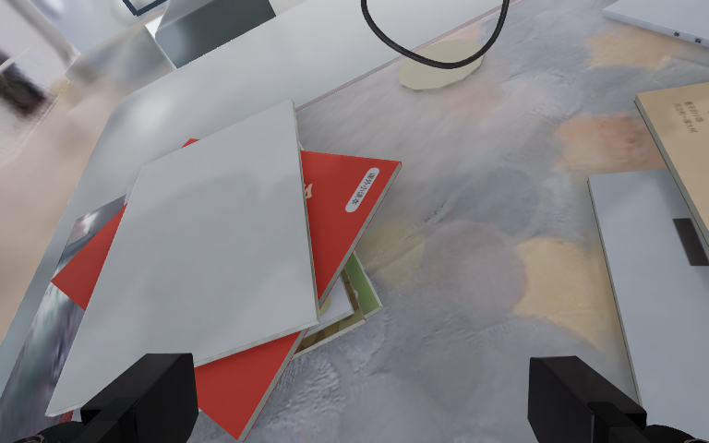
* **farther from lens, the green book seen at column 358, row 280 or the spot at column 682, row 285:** green book seen at column 358, row 280
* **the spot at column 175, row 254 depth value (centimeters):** 23.4
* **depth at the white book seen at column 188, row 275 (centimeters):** 21.6
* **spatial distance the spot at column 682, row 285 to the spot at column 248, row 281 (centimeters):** 19.6
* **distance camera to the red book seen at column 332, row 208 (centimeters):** 21.5
